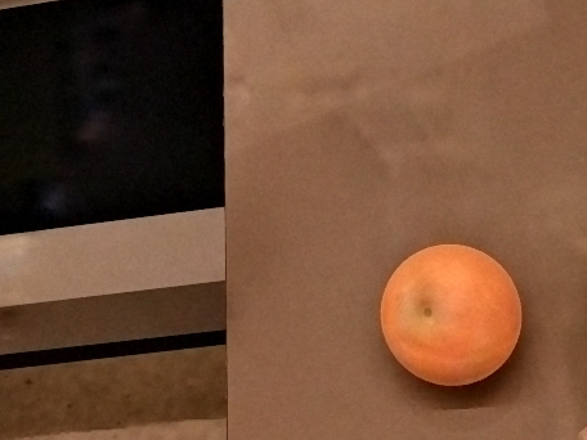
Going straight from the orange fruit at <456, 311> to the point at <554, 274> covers 10.3 cm.
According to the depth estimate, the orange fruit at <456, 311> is 55.0 cm from the camera.
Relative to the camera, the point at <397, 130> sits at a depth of 70.0 cm.
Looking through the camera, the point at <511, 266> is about 63.4 cm away.
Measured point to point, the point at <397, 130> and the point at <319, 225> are 8.3 cm apart.
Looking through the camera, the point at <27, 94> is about 105.7 cm away.
